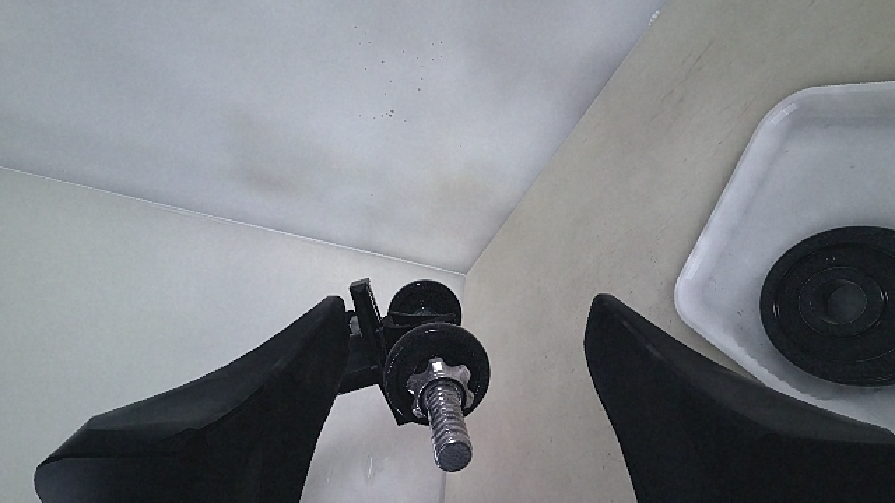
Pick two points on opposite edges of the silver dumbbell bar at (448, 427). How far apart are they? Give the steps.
True span: about 2.3 cm
Opposite edges: (430, 430), (465, 425)
Apparent span = sqrt((465 - 430)^2 + (430 - 425)^2) = 35 px
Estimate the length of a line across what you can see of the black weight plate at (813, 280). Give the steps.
True span: about 9.1 cm
Opposite edges: (827, 230), (827, 381)
Apparent span = 381 - 230 = 151 px
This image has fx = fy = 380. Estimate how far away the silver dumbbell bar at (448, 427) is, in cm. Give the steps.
Depth = focal length * true span / apparent span = 380 * 2.3 / 35 = 25.0 cm
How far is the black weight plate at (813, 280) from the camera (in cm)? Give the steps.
Depth = focal length * true span / apparent span = 380 * 9.1 / 151 = 22.9 cm
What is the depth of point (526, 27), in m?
0.538
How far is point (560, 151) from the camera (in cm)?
70.8
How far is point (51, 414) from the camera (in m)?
0.771
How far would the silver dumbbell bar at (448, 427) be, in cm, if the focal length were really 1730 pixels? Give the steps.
Depth = focal length * true span / apparent span = 1730 * 2.3 / 35 = 113.7 cm
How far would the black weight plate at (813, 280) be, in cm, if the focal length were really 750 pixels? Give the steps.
Depth = focal length * true span / apparent span = 750 * 9.1 / 151 = 45.2 cm
